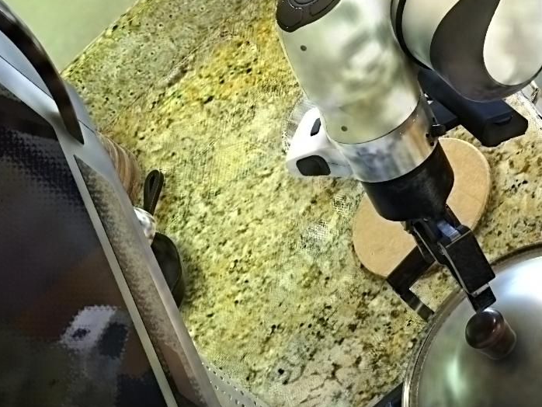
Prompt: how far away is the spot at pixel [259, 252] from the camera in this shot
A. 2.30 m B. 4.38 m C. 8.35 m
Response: A.

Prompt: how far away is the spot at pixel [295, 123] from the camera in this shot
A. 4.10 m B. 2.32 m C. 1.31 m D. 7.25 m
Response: B.

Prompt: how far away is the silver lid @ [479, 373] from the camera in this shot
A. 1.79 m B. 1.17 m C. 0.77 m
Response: A.

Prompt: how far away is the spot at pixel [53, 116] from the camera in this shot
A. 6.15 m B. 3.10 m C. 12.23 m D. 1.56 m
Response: D.

